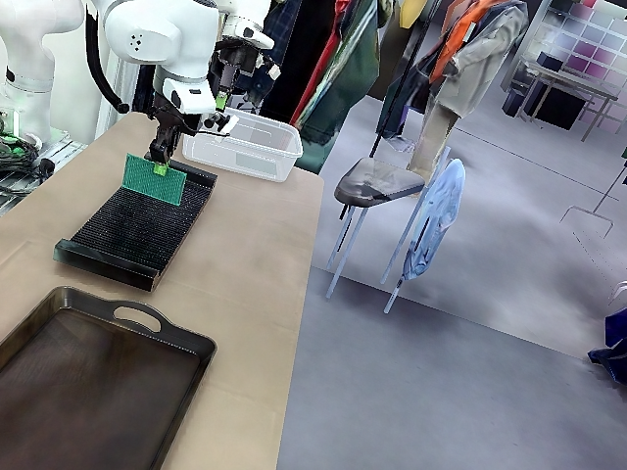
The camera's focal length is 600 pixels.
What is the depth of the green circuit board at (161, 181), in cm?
116.1
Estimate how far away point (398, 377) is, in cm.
256.1
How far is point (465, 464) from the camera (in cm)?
225.7
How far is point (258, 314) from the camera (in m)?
1.139
